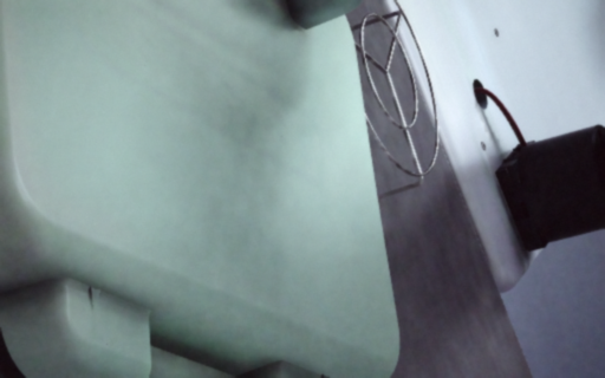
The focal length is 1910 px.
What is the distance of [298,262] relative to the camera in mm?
652

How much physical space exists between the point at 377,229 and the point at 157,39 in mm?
153

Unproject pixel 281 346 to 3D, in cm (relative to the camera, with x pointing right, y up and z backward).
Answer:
(-0.7, -5.2, -63.5)

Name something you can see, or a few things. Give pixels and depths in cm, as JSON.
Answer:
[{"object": "wire steaming rack", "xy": [418, 183], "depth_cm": 95.6}]

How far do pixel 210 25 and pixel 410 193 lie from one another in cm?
39.1

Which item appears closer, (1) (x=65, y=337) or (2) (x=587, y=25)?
(1) (x=65, y=337)

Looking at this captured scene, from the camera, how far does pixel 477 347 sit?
1.042 meters

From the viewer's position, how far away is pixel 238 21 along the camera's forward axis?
2.172 feet

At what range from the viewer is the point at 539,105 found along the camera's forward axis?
1.241 m

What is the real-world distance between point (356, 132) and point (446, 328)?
0.298 meters

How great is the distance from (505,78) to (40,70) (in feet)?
2.266

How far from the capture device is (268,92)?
0.668 m

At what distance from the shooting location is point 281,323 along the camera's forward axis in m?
0.630

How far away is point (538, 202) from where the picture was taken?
44.65 inches

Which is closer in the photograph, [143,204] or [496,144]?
[143,204]

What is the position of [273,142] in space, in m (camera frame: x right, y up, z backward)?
(-0.010, 0.016, -0.660)

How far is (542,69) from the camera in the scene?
49.87 inches

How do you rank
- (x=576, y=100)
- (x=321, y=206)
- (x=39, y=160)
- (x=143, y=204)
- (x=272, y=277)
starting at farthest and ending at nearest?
(x=576, y=100)
(x=321, y=206)
(x=272, y=277)
(x=143, y=204)
(x=39, y=160)
